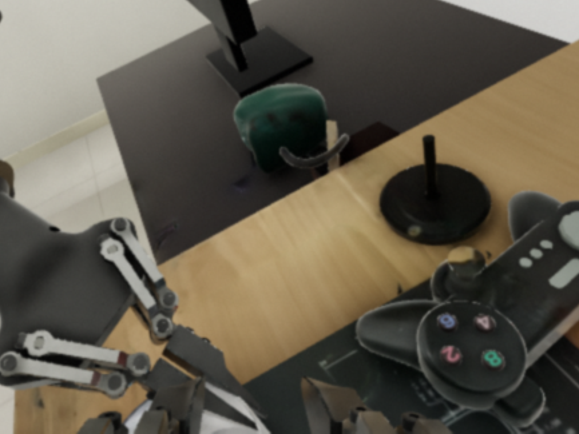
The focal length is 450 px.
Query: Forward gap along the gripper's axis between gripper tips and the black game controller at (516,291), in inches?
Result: 2.4
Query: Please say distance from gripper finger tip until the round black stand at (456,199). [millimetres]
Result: 235
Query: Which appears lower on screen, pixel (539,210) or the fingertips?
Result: the fingertips
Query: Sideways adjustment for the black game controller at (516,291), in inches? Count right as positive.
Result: 5.8
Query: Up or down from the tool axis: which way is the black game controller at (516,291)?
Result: up
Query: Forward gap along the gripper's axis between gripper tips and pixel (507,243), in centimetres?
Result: 12.8
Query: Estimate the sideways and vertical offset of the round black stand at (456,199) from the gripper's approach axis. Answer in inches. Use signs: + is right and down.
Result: (6.3, -3.3)
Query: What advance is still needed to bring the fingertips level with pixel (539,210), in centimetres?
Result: 9.0
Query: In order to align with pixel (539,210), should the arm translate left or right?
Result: right
